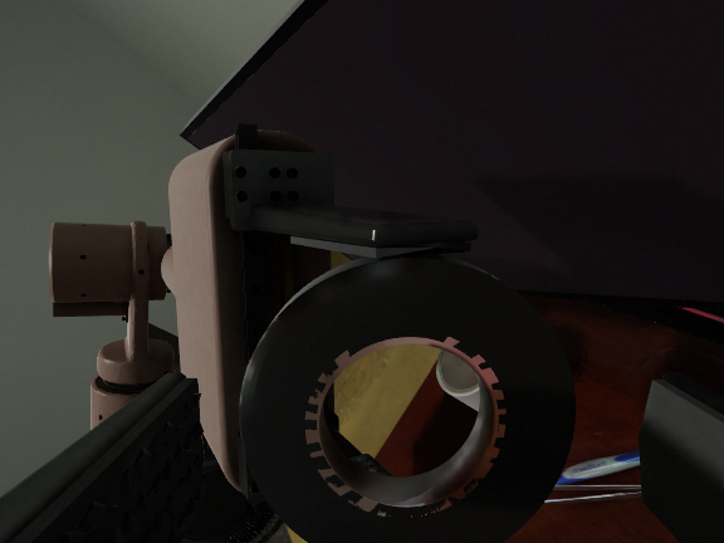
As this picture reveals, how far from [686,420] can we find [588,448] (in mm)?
401

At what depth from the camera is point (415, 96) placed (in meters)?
0.27

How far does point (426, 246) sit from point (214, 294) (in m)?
0.11

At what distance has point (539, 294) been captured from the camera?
0.44 m

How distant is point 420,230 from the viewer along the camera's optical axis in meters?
0.09

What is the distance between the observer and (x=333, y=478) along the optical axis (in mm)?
100

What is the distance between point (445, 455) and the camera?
21.10 inches

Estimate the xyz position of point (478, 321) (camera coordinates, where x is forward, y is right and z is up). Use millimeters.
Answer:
(94, 23, -10)

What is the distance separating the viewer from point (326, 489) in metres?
0.10

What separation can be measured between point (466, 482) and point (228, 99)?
361 millimetres

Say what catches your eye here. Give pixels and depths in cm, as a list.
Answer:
- tweezers (615, 497): 38.1 cm
- tape roll (307, 465): 10.0 cm

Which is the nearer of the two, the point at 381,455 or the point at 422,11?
the point at 422,11

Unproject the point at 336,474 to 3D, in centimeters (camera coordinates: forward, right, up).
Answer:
(10.0, -0.5, -4.3)

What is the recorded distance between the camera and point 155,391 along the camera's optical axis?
0.255ft

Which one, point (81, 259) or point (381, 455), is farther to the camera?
point (381, 455)

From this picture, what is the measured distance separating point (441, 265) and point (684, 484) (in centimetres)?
5.4

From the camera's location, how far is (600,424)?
1.398 feet

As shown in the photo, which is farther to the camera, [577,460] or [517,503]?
[577,460]
